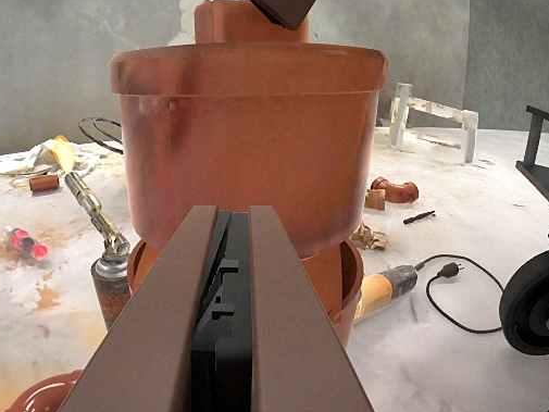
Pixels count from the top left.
I'm teleoperating. How do I nudge the gripper in its own frame to get to the surface at [156, 90]?
23 mm to the left, 34 mm up and 45 mm forward
pointing at the surface at [133, 58]: required horizontal and vertical move
31 mm to the left and 45 mm up
how far till the fingertips are even with the blowtorch at [110, 271]
288 mm
The blowtorch at [110, 271] is to the right of the end effector, true? Yes or no?
no
